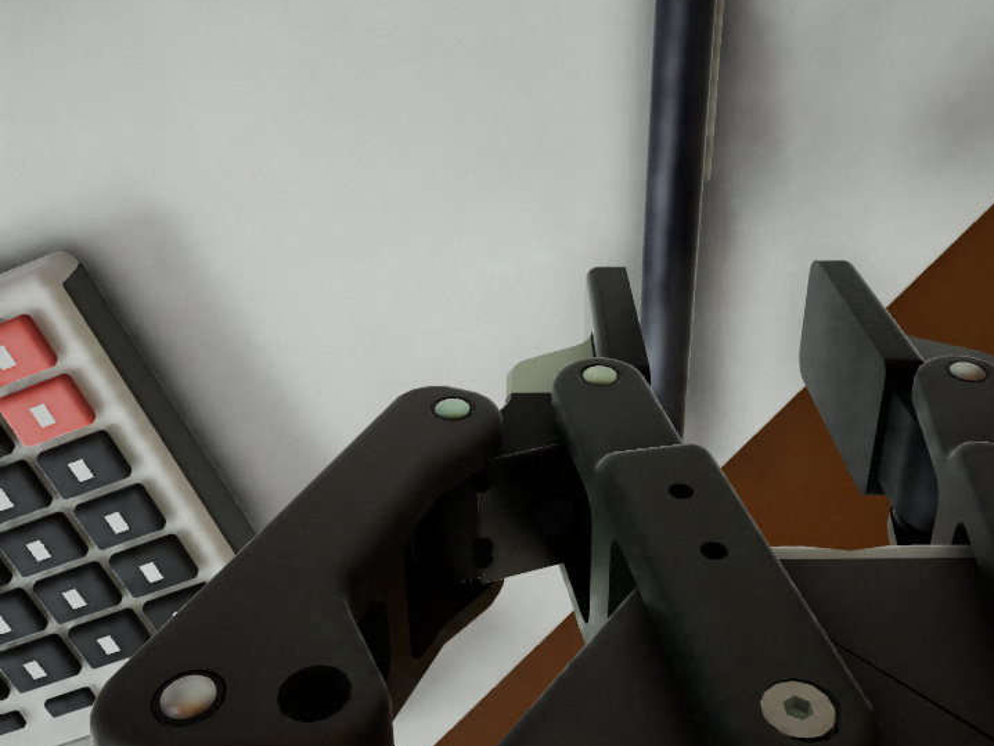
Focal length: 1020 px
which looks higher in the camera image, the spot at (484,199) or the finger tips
The spot at (484,199)
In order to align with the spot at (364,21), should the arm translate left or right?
Left
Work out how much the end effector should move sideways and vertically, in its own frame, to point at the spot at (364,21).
Left: 5.8 cm / up: 4.5 cm
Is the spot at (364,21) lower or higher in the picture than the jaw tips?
Higher
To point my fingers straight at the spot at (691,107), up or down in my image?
Up
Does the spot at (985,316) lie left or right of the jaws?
Right
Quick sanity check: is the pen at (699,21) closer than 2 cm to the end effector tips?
No
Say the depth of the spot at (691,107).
Approximately 16.7 cm
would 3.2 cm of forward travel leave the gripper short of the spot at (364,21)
No
